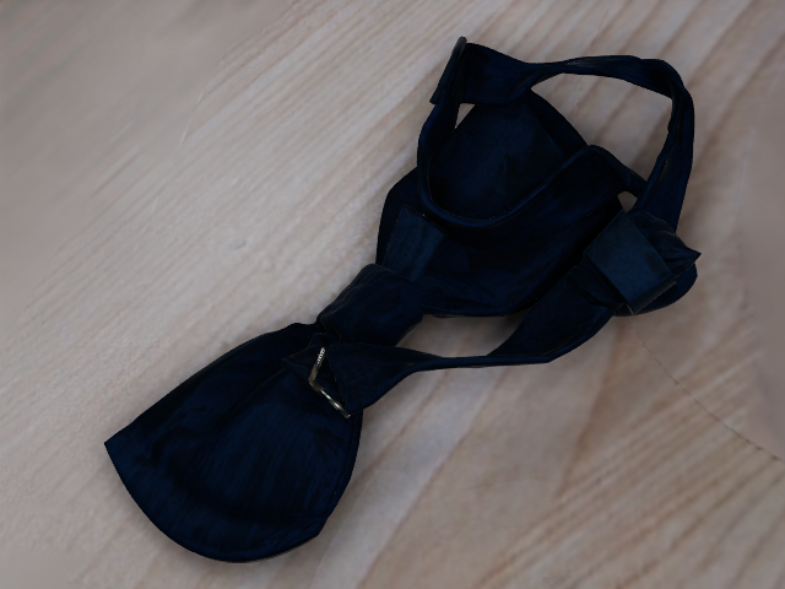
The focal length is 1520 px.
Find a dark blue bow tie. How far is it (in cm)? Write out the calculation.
Pixel: (513, 195)
Endpoints: (225, 561), (664, 61)
Apparent size = sqrt((664 - 225)**2 + (561 - 61)**2) = 665 px
Real size ~ 13.3 cm
Depth = focal length * real size / apparent size = 1520 * 13.3 / 665 = 30.4 cm
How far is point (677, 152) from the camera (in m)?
0.31
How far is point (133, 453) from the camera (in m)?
0.31
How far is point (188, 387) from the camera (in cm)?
31.0
